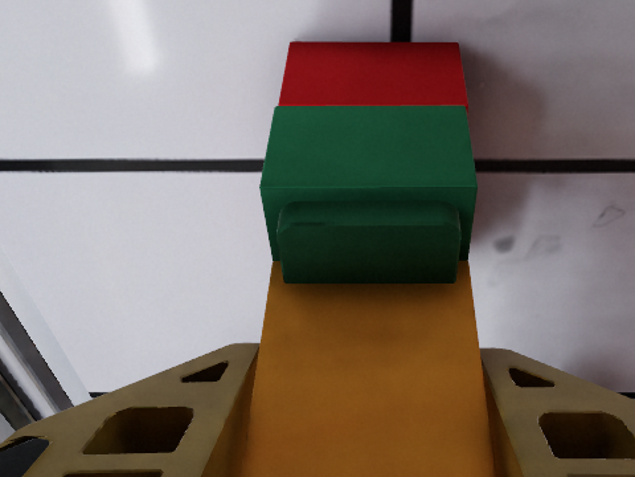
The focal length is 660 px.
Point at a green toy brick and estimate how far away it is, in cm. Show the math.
Location: (349, 227)
Edge pixels: (260, 194), (475, 194)
Span in the image = 475 - 260 = 215 px
Actual span ~ 3.1 cm
Depth = focal length * actual span / span in the image = 660 * 3.1 / 215 = 9.5 cm
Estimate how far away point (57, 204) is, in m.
0.154
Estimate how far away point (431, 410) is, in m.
0.088
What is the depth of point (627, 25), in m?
0.122
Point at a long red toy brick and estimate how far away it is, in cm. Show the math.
Location: (314, 61)
Edge pixels: (284, 70), (464, 78)
Span in the image = sqrt((464 - 284)**2 + (78 - 70)**2) = 180 px
Actual span ~ 3.1 cm
Depth = focal length * actual span / span in the image = 660 * 3.1 / 180 = 11.4 cm
